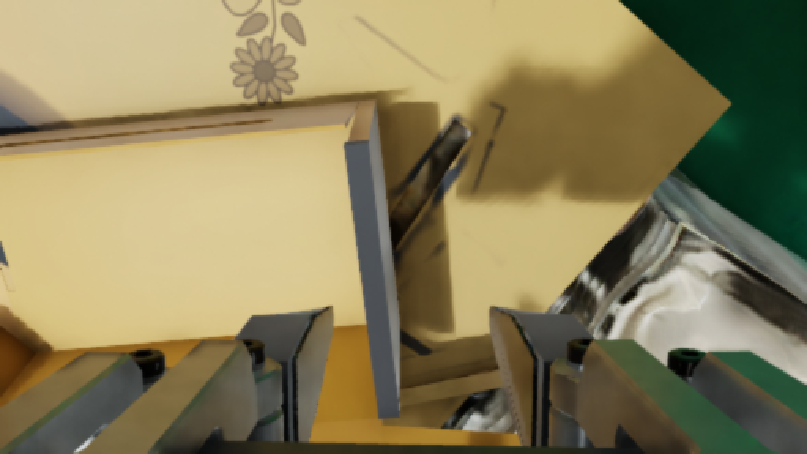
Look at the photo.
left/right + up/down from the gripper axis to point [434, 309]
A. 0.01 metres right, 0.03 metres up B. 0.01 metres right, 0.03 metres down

B

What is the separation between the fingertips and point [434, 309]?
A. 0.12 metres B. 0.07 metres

A

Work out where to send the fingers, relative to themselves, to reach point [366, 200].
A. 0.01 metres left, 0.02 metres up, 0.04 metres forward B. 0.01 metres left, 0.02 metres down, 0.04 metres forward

A

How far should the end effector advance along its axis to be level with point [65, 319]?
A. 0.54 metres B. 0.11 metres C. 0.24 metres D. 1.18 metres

B

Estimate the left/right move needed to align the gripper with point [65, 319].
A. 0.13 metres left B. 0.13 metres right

A

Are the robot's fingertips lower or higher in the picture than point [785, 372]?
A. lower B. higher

B

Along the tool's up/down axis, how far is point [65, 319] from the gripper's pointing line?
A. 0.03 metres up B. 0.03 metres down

B

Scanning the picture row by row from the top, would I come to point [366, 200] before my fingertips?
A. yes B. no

A

